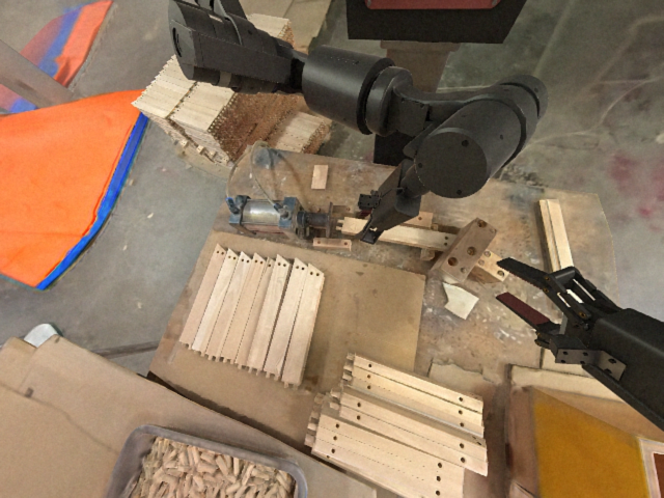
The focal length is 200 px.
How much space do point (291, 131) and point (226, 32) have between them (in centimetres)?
126.6

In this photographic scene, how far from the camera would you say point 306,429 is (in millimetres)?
473

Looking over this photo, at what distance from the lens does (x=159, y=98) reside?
1.155 meters

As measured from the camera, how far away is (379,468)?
368 mm

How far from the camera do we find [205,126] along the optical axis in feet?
3.447

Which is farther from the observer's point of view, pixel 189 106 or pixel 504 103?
pixel 189 106

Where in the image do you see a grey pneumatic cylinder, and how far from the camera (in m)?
(289, 218), 0.521 m

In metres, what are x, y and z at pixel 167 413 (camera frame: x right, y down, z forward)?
(-0.383, 0.383, 0.460)

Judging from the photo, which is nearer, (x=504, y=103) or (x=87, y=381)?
(x=504, y=103)

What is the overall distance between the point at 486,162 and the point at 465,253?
15.13 inches

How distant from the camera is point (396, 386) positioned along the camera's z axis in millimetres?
434

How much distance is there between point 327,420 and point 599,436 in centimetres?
44.1

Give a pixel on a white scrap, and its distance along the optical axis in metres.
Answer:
(457,304), 0.495 metres

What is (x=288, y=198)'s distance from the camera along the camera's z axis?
53.8cm

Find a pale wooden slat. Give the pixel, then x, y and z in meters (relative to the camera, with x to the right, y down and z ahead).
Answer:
(432, 237), at (0.253, -0.030, 0.500)

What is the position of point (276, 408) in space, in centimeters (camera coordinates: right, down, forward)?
(-13.9, 39.7, 49.3)

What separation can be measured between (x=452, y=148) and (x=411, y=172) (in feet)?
0.463

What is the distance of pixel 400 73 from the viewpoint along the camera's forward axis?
191 mm

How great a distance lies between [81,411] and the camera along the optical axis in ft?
1.592

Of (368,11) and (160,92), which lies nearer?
(368,11)
